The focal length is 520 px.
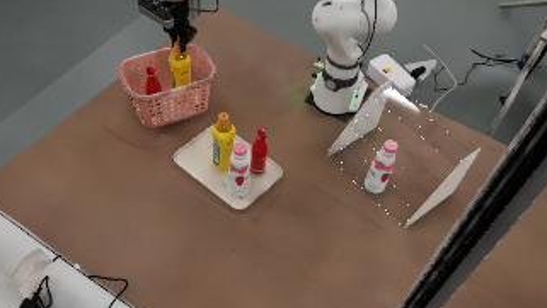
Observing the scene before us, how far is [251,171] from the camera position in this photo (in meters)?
1.63

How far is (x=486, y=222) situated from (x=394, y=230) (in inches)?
43.68

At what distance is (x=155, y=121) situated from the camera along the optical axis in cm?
171.5

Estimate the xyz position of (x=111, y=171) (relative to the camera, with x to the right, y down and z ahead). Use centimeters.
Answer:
(-50.4, 5.8, 161.7)

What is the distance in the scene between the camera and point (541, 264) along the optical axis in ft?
5.03

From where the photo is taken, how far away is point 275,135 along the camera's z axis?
69.84 inches

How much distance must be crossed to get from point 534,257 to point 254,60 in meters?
1.17

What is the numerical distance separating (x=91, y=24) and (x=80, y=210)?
198.9 cm

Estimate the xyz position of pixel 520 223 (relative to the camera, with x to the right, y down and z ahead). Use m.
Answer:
(0.766, 0.222, 1.623)

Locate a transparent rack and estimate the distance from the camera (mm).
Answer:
(406, 160), 1625 mm

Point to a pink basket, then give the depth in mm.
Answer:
(143, 111), 1667 mm

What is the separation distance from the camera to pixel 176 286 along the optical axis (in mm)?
1382

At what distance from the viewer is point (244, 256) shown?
1.46 m

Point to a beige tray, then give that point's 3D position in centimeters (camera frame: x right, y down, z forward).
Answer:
(195,155), at (-25.2, 1.1, 168.3)

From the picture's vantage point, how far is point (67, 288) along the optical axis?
1352 mm

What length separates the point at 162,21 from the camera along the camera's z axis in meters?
1.46

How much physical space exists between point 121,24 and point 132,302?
2.27 metres
